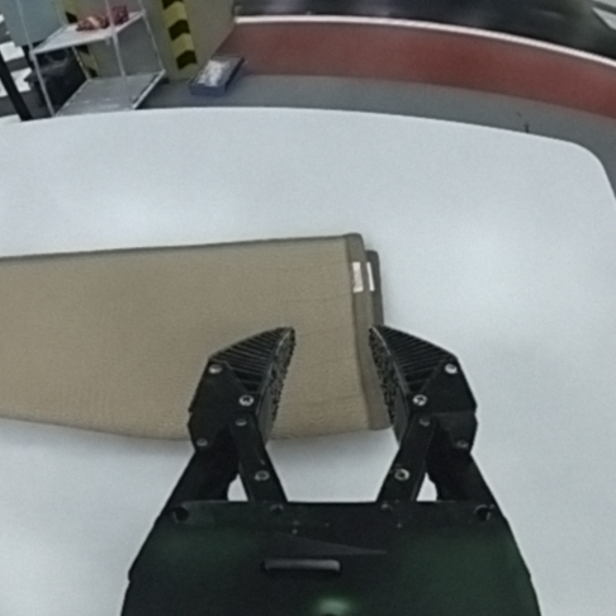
1. For this image, determine the depth of the rack at (128,95). No need to be exact. Spell it out.
One hundred seventy-one centimetres
2. What's the distance between the rack at (128,95) and the surface at (102,389)? No need to be exact. Spell it out.
One hundred ninety centimetres
3. Guess how far the surface at (250,583) is from the lens. No need to be exact. Spell it out.
Seven centimetres
4. How far does the surface at (432,356) sit from the surface at (540,311)? No need to be exact. Spell it out.
Twenty centimetres
5. Are the camera and the surface at (102,389) more than 40 centimetres apart? Yes or no?
No
6. Estimate the extra distance from the camera to the surface at (615,468) compared with the surface at (432,356). No need to be exact. Spell it out.
Seven centimetres
7. Can you see whether the surface at (563,559) or the surface at (540,311) is farther from the camera?
The surface at (540,311)
8. Tell me the distance between the camera and the surface at (458,129). No need to be exact. Spell it out.
Forty-three centimetres
